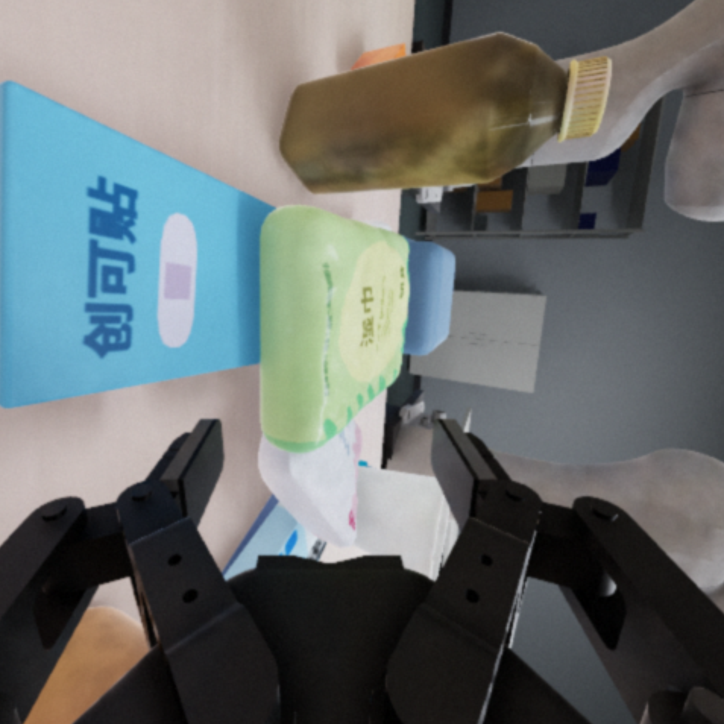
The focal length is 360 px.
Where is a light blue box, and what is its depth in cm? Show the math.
Position in the image: (56, 307)
Endpoints: (103, 124), (103, 391)
Size in the image = 391 - 124 = 267 px
Actual size ~ 7.2 cm
Distance = focal length * actual size / size in the image = 360 * 7.2 / 267 = 9.7 cm
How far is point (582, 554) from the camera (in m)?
0.086
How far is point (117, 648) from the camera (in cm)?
12.4
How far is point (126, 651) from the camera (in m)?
0.123
